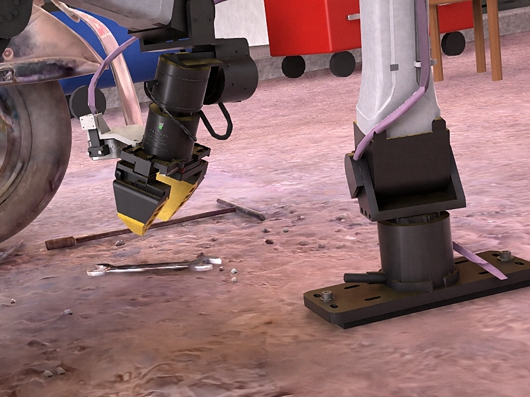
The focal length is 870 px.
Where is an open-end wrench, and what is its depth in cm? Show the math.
Pixel: (201, 263)
Edge pixels: (87, 272), (221, 262)
Span in pixels = √((221 − 87)² + (272 − 262)²) = 134 px
Real span ≈ 16.1 cm
Distance = focal length × real span ÷ span in pixels = 870 × 16.1 ÷ 134 = 104.5 cm
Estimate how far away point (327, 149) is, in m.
1.699
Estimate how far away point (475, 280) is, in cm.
75.2
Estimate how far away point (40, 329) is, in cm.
85.7
